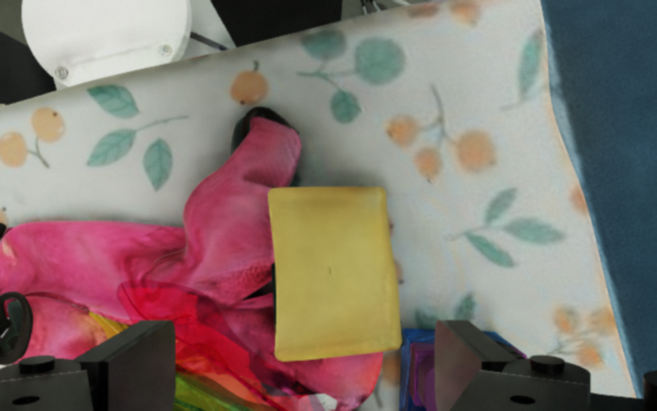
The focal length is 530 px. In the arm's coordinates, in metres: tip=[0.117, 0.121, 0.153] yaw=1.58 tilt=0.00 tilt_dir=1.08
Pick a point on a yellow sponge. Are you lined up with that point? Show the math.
Yellow sponge: pixel (338, 233)
Spot straight below the gripper: (317, 272)
Gap right in the picture ≈ 0.012 m
Gap up in the picture ≈ 0.022 m
Picture right, in the arm's axes = (cos(yaw), sin(yaw)) = (cos(1.58), sin(1.58)) = (-0.009, 1.000)
Picture up, in the arm's axes = (-sin(yaw), cos(yaw)) = (-1.000, -0.009)
Move = gap right × picture right + gap up × picture up = 0.012 × (-0.009, 1.000) + 0.022 × (-1.000, -0.009) = (-0.022, 0.012) m
Target = tip + move = (0.117, 0.121) + (-0.022, 0.012) = (0.095, 0.133) m
Length of the move = √((-0.022)² + 0.012²) = 0.025 m
Lined up (within 0.02 m)? 0.025 ≥ 0.02, so no
